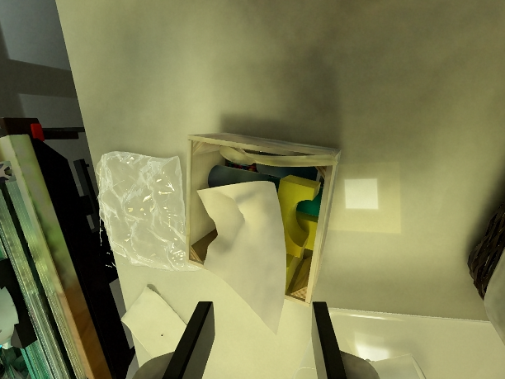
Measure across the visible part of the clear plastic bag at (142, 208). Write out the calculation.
Actual span ~ 16.0 cm
Edges: (131, 152), (155, 268)
Apparent span = sqrt((155 - 131)**2 + (268 - 152)**2) = 118 px
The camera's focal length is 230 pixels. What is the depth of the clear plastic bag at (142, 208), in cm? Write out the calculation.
Distance from the camera = focal length * actual span / apparent span = 230 * 16.0 / 118 = 31.2 cm
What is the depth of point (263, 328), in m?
0.299
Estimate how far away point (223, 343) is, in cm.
33.0
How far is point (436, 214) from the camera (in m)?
0.206
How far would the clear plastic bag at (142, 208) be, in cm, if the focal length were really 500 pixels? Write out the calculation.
Distance from the camera = focal length * actual span / apparent span = 500 * 16.0 / 118 = 67.8 cm
